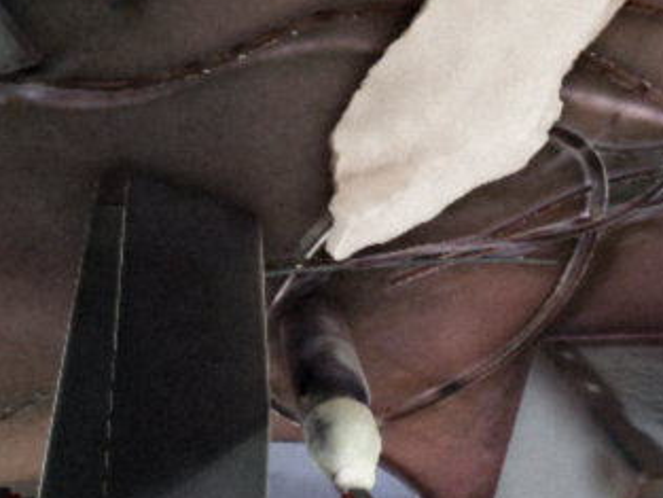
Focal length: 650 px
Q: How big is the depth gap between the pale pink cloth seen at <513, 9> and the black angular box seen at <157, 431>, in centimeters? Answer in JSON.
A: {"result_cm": 11.9}
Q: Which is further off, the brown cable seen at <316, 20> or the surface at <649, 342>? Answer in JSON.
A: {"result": "surface at <649, 342>"}
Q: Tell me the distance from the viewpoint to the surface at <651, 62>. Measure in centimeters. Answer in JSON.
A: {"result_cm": 32.2}
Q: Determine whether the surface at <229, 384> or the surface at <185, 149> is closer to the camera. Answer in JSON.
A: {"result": "surface at <229, 384>"}
